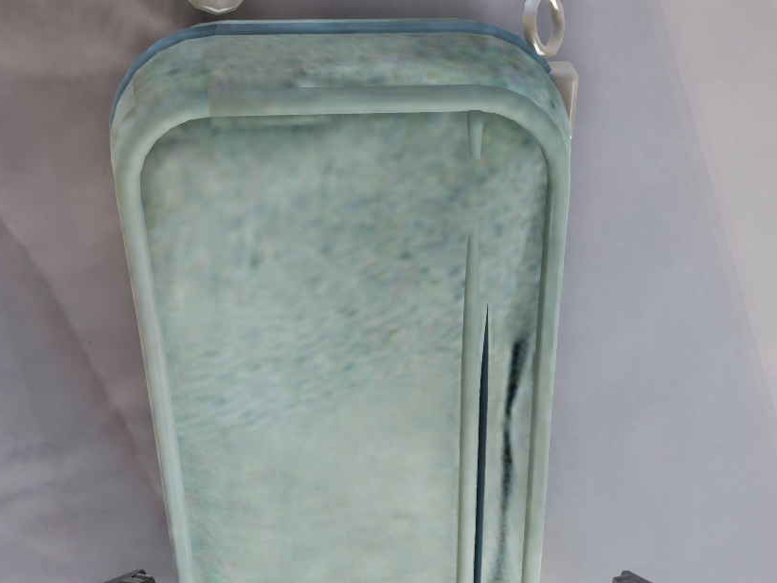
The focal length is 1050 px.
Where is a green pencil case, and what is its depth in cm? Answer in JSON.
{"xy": [339, 320], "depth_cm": 15.5}
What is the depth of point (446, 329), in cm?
15.8
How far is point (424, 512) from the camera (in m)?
0.177
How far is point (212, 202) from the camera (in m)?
0.144
